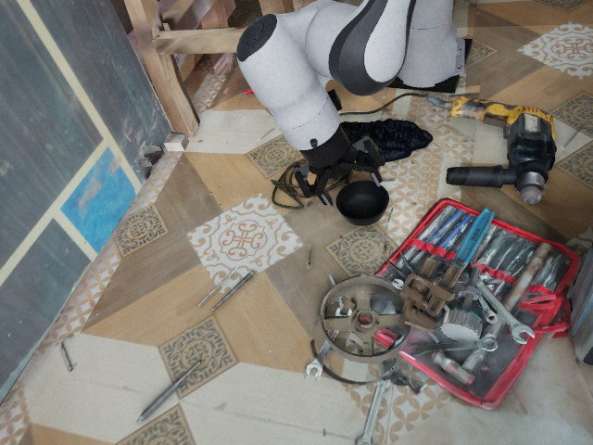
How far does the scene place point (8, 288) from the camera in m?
0.722

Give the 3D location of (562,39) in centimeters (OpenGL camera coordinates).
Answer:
(66.7, 45.8, -115.4)

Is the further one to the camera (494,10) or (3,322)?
(494,10)

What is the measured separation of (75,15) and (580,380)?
977 mm

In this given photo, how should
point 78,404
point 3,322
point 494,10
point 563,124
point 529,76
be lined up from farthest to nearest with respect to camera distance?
point 494,10
point 529,76
point 563,124
point 78,404
point 3,322

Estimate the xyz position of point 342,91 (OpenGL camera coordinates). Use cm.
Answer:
(11.9, 33.9, -119.0)

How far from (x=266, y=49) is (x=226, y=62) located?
79.2 centimetres

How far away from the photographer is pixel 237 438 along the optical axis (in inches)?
27.22

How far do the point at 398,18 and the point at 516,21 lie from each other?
0.891 m

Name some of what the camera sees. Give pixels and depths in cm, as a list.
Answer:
- grey metal rod (241, 282): 85.9 cm
- gear (454, 328): 69.1 cm
- metal wheel (372, 322): 74.4 cm
- silver wrench (381, 390): 69.1 cm
- pipe wrench (420, 284): 73.1 cm

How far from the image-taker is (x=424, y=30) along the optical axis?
101.3 cm

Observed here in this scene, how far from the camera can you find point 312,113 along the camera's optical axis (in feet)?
2.104

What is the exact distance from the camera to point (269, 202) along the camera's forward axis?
3.241 ft

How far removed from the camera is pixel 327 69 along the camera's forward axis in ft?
1.954

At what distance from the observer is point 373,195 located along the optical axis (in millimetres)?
924

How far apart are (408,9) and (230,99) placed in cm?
78.1

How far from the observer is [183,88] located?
1127 mm
